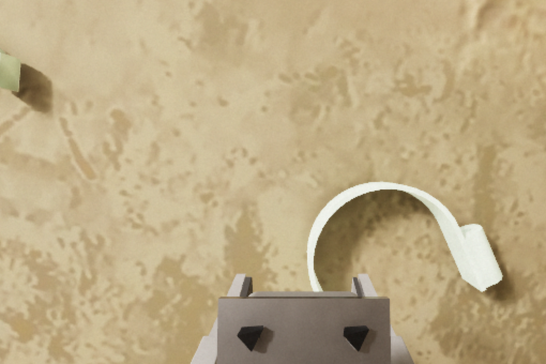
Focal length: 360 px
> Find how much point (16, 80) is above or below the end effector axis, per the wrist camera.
Point (16, 80) is 8.8 centimeters up.
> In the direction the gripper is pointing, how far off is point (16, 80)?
Something like 8.6 centimeters.
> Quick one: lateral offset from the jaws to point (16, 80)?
17.0 centimeters to the left.
